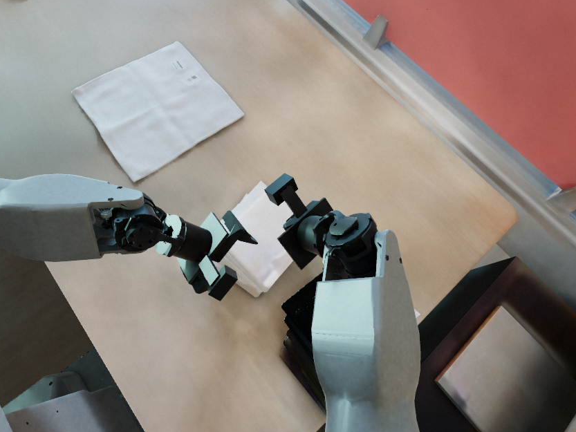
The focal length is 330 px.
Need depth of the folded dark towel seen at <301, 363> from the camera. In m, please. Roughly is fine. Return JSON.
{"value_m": 0.61}
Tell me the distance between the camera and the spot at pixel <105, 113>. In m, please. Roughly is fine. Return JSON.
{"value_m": 0.77}
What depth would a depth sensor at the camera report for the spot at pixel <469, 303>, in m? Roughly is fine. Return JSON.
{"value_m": 0.87}
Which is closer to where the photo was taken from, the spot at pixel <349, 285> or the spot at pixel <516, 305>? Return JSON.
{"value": "spot at pixel <349, 285>"}
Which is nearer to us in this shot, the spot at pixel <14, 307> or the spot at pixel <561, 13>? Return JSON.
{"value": "spot at pixel <561, 13>"}
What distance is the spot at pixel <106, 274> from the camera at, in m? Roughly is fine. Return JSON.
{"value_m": 0.66}
